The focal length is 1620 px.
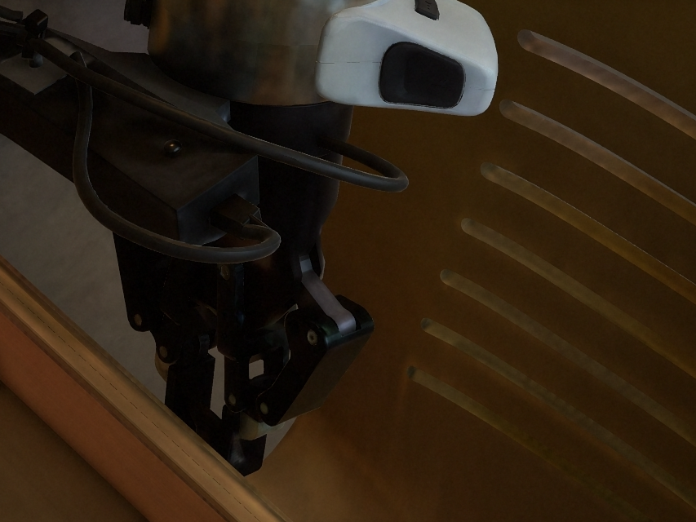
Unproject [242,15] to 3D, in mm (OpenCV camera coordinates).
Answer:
(-37, -85, 561)

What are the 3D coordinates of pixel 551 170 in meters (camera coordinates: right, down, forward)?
(0.093, -0.042, 0.741)

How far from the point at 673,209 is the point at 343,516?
1.085 feet

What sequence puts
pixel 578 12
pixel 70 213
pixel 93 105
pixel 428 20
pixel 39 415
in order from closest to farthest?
pixel 93 105 < pixel 428 20 < pixel 578 12 < pixel 39 415 < pixel 70 213

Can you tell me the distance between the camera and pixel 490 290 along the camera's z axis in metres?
0.801

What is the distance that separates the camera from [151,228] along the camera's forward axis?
52.6 cm

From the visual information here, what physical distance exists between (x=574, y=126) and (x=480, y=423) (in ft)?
0.657

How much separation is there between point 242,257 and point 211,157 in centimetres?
5.3

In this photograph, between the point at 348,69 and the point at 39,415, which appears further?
the point at 39,415

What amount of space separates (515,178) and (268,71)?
0.739 ft

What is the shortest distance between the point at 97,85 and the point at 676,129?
266 mm

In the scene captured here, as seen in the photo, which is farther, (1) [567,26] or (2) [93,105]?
(1) [567,26]

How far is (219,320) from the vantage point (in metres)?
0.643

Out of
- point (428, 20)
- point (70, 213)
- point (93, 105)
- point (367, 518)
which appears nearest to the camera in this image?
point (93, 105)

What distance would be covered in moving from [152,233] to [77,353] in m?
0.181

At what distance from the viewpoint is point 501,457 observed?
0.858m

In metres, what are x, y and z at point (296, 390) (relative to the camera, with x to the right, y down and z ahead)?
(-0.020, 0.050, 0.627)

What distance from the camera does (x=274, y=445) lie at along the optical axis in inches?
55.67

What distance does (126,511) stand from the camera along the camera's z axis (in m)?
0.714

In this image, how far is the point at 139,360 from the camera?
144.8cm

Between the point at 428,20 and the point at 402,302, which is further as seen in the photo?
the point at 402,302

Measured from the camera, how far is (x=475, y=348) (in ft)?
2.737

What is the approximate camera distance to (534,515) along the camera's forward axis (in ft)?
2.852
